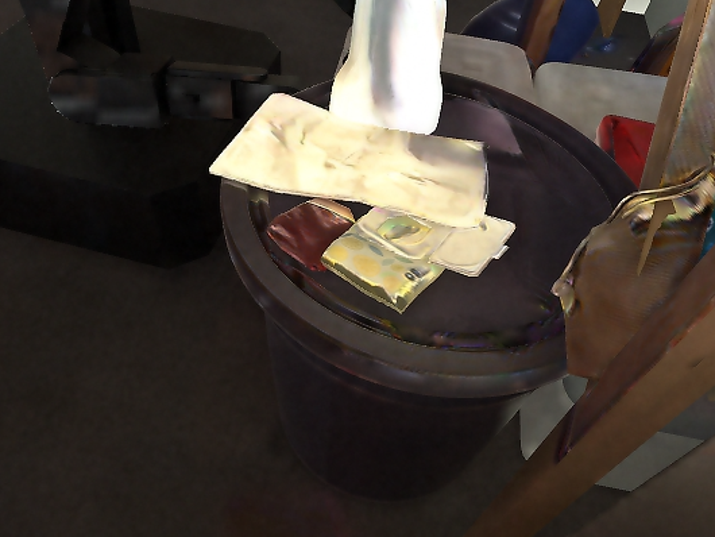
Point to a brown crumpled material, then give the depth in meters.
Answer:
(598, 323), 0.485 meters

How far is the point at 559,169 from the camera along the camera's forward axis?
706 mm

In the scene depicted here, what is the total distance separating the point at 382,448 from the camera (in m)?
0.726

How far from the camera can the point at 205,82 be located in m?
0.852

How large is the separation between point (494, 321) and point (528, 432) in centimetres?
51.5

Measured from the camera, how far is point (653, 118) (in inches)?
45.04

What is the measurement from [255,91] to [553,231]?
490mm

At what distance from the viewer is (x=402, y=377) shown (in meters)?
0.502

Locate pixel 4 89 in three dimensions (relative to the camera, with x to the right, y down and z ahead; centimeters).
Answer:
(-71.9, -36.4, 114.8)

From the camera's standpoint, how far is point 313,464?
914 millimetres

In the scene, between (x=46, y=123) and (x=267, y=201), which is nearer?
(x=267, y=201)

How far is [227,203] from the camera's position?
603 millimetres

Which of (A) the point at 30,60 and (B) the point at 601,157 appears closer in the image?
(B) the point at 601,157

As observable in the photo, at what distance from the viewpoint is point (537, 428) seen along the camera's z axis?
0.928 metres

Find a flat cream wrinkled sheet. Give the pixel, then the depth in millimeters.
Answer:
[422, 172], 616 millimeters

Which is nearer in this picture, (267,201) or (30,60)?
(267,201)

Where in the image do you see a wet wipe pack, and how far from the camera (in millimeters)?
(393, 248), 545 millimeters

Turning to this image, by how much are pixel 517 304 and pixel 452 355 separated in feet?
0.335

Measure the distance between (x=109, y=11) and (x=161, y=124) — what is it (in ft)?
1.397

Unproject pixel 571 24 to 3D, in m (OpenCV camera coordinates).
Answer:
(0.514, -0.586, 1.359)
